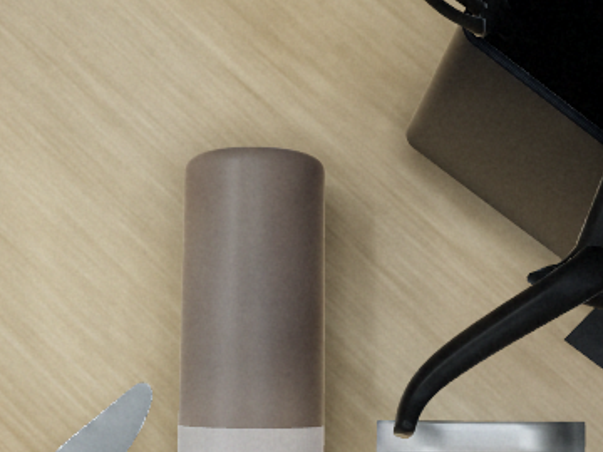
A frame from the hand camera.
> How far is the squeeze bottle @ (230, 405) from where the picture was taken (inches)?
12.2
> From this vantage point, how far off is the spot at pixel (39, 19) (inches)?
14.7
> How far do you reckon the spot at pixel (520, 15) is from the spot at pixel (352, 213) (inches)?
3.6
